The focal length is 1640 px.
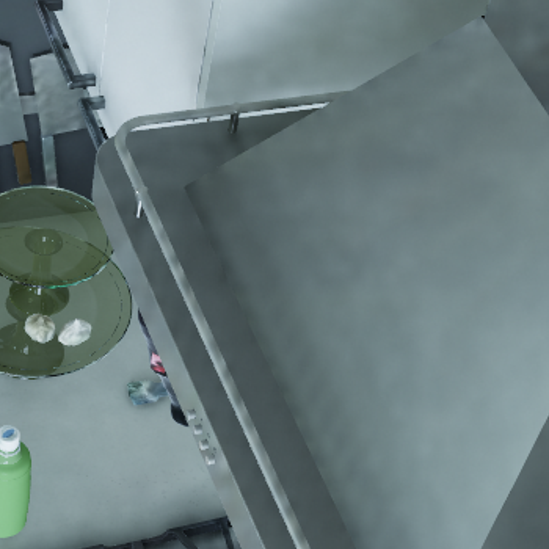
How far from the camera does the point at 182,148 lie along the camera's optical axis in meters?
1.714

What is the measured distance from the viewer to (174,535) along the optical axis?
230.5 centimetres

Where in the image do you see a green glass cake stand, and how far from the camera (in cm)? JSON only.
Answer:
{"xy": [76, 242], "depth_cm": 240.9}

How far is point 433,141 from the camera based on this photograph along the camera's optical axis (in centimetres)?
143.6

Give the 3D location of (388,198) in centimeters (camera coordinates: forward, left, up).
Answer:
(146.1, -10.1, 6.7)

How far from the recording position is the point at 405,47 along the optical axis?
6.052 ft

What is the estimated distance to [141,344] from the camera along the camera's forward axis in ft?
8.516

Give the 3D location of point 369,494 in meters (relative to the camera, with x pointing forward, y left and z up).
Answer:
(1.401, -0.081, -0.189)

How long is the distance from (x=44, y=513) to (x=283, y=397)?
3.069 ft

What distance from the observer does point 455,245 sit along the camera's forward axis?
1.391 metres

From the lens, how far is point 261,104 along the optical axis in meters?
1.729

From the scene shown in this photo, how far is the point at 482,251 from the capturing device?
4.490ft
